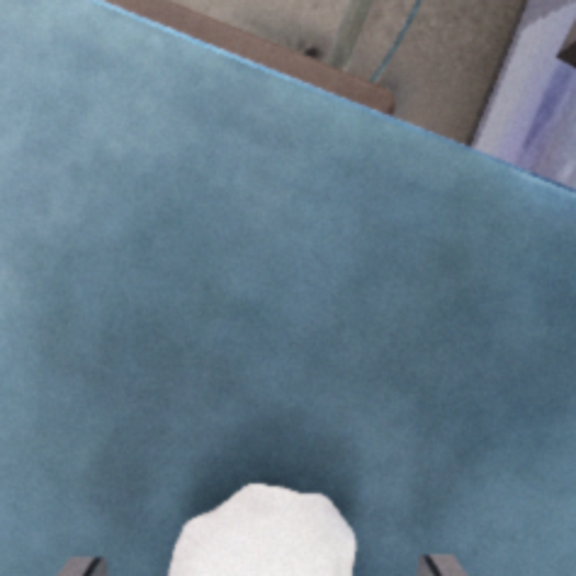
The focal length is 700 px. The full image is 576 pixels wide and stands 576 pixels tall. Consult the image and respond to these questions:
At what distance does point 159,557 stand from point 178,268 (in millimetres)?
73

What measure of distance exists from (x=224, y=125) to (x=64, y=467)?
0.090 meters

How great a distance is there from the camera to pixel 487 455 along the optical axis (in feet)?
0.564

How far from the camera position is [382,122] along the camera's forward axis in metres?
0.172

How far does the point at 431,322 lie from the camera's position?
0.563 ft

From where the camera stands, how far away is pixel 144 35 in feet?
0.558

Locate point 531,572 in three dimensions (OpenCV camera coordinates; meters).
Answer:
(0.063, 0.073, 0.172)

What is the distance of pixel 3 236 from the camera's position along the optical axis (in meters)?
0.169

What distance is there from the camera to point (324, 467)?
6.71 inches

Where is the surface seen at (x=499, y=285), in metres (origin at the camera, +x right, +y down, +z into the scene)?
(0.051, 0.000, 0.172)

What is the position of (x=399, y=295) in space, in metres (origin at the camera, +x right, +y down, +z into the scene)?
(0.027, 0.003, 0.171)

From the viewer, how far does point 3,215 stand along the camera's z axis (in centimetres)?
16.9

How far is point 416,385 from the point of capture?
0.562 ft

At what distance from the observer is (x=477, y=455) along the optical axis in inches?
6.76
